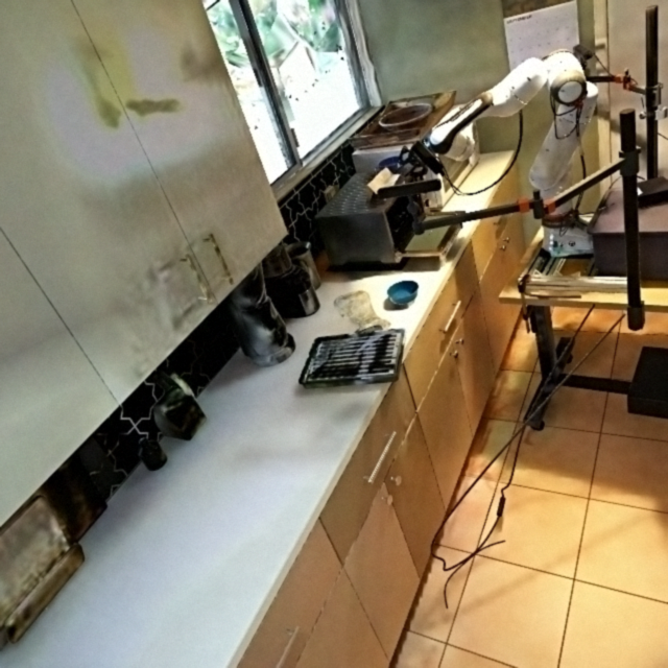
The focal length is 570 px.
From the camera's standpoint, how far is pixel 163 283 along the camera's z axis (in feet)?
4.382

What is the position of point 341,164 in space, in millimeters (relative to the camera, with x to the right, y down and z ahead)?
(37, -801, 2709)

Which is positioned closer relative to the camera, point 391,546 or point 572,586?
point 391,546

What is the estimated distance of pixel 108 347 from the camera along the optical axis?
3.981ft

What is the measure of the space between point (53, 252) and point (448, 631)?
1775mm

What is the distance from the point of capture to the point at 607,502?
2.229 meters

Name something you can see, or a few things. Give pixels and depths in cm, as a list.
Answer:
- dark rectangular tray (361,381): 174.7 cm
- drawer (481,239): 249.9 cm
- rectangular slatted rack (356,361): 181.9 cm
- dark jar (150,457): 168.0 cm

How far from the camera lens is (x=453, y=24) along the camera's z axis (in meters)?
2.667

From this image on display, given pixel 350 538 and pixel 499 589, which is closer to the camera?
pixel 350 538

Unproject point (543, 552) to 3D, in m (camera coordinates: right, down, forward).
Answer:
(0.782, 0.817, 2.142)

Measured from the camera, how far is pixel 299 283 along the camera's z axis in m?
2.098

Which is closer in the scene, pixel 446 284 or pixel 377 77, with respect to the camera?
pixel 446 284

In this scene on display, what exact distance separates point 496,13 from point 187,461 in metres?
2.318

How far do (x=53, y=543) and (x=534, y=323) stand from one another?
1.781 meters

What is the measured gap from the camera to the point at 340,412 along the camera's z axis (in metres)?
1.682

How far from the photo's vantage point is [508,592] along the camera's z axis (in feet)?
6.759

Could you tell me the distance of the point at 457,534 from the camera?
7.559 feet

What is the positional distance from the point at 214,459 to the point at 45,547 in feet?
1.556
